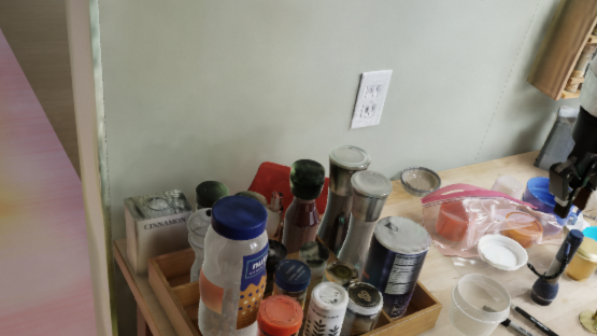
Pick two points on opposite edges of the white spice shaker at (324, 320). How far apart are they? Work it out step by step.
Actual size ≈ 4.9 cm
Opposite edges: (306, 317), (341, 324)
Size in pixels = sqrt((341 - 306)^2 + (324 - 317)^2) = 36 px
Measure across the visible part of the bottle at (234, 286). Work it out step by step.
Actual size ≈ 7.9 cm
Opposite edges: (199, 283), (264, 290)
Size in pixels = sqrt((264 - 199)^2 + (290 - 283)^2) = 65 px
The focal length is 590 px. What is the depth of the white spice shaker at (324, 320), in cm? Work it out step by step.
Depth = focal length * actual size / size in pixels = 590 * 4.9 / 36 = 80.3 cm
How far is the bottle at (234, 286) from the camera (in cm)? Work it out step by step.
Depth = focal length * actual size / size in pixels = 590 * 7.9 / 65 = 71.7 cm
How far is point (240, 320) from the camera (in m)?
0.734
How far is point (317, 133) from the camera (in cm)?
105.1
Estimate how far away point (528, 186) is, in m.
1.238
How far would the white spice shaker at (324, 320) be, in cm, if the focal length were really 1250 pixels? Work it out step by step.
Depth = focal length * actual size / size in pixels = 1250 * 4.9 / 36 = 170.1 cm
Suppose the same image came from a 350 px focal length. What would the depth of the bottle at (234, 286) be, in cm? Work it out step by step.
Depth = focal length * actual size / size in pixels = 350 * 7.9 / 65 = 42.5 cm
